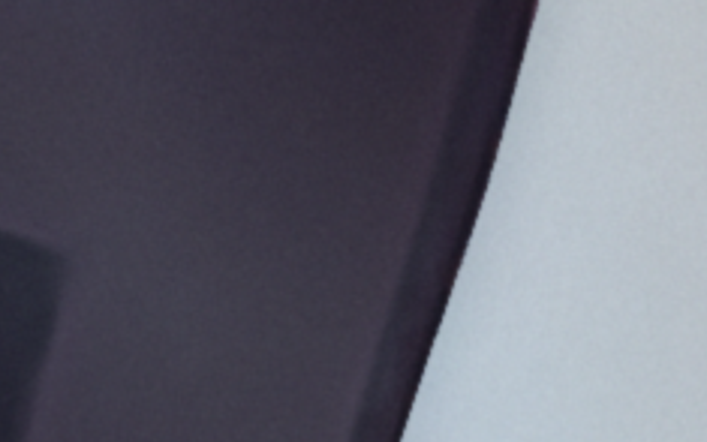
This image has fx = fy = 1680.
From the camera's point of view, is the point at (x=64, y=335) or the point at (x=392, y=85) farther away?
Answer:
The point at (x=392, y=85).
From the camera's point of view, is the point at (x=374, y=413) or the point at (x=31, y=419) farther away?
Answer:
The point at (x=374, y=413).
From the camera's point of view, is the point at (x=404, y=392) or the point at (x=82, y=299) farther away?
Answer:
The point at (x=404, y=392).
distance from camera to the point at (x=200, y=199)?
Answer:
Approximately 0.220 m.
